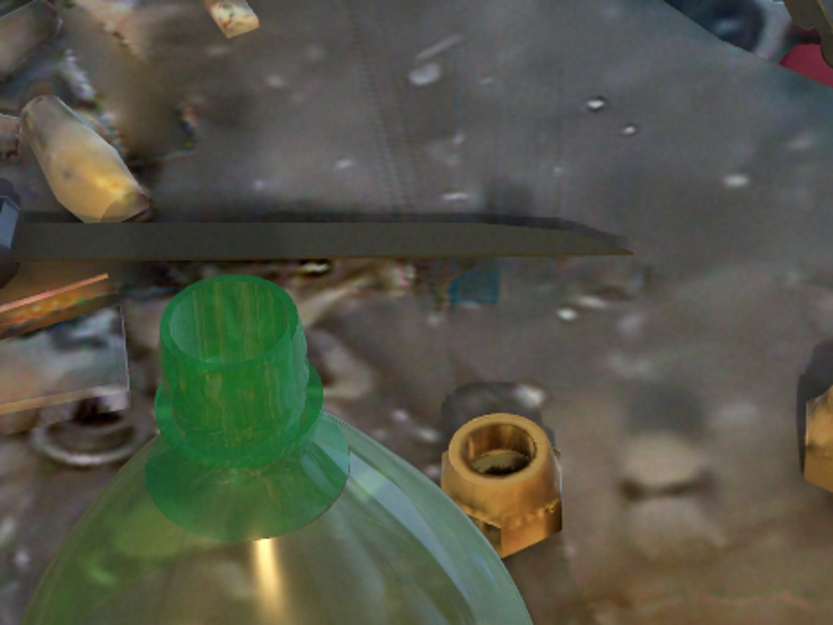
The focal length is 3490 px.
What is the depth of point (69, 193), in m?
0.804
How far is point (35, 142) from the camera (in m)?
0.815
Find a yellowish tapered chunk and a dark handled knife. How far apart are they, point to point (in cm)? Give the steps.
Yellowish tapered chunk: pixel (56, 148), depth ≈ 80.9 cm
Dark handled knife: pixel (410, 237), depth ≈ 78.4 cm
Offset in the image plane ≈ 8.6 cm
Depth offset = 80.9 − 78.4 = 2.5 cm
Straight-line distance = √(offset in the image plane² + depth offset²) = √(8.6² + 2.5²) = 9.0 cm
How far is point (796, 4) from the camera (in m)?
0.697
